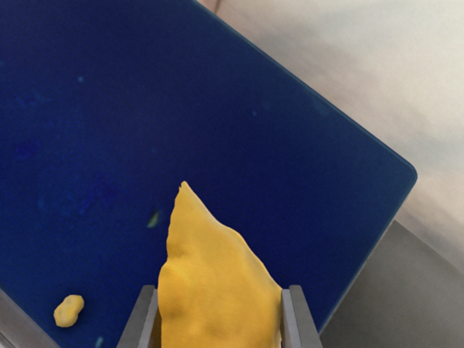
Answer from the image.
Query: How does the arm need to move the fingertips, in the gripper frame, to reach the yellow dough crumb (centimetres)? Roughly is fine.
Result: Head 7 centimeters left, 3 centimeters down and 3 centimeters forward.
